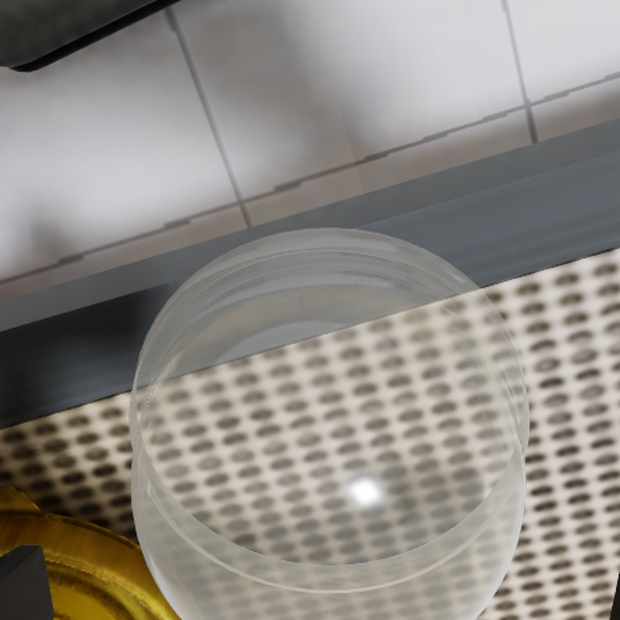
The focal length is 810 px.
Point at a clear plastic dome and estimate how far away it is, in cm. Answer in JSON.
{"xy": [291, 400], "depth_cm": 10.3}
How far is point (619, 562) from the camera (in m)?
0.16
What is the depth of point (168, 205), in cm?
84.9
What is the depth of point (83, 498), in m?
0.16
